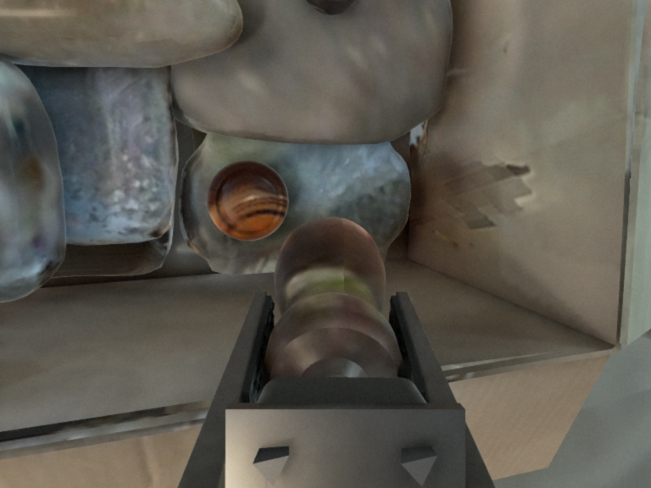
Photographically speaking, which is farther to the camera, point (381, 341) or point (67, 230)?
point (67, 230)

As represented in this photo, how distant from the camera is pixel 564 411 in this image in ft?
1.008

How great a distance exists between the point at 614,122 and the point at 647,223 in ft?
0.211

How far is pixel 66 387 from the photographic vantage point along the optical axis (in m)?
0.234

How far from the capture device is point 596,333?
27.8cm

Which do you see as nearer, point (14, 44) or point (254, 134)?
point (14, 44)

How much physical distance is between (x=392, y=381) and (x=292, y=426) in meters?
0.020

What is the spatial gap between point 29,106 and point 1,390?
169 mm

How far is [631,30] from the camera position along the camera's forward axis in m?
0.239

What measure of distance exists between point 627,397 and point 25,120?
60.78 inches

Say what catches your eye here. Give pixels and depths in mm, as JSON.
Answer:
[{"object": "round wooden box", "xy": [253, 187], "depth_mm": 346}]

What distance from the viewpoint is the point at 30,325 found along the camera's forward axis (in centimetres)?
33.0

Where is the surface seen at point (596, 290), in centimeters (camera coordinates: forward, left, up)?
(27.6, -17.5, -3.0)

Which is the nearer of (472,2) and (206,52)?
(206,52)

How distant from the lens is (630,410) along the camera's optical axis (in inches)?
49.60

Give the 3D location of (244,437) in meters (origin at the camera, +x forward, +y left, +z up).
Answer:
(0.048, 0.009, -0.022)

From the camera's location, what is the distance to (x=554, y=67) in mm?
294

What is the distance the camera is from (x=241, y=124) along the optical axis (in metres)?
0.358
